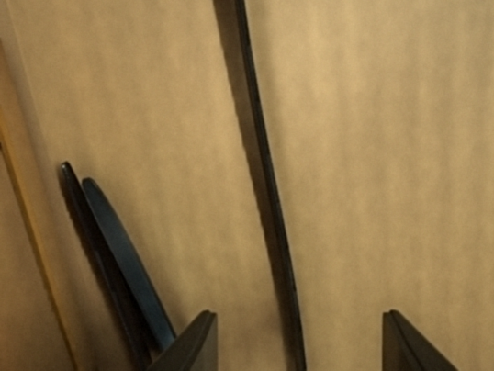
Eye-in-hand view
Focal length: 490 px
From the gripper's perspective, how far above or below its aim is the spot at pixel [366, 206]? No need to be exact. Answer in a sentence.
It's 1 inch up.
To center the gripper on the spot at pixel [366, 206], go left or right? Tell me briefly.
Right, as far as I can tell.
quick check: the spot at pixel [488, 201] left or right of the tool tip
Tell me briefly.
Hmm, right.
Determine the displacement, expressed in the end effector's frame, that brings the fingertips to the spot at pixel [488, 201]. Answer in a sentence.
Move the gripper 3.8 cm right, 2.3 cm up and 1.3 cm forward.
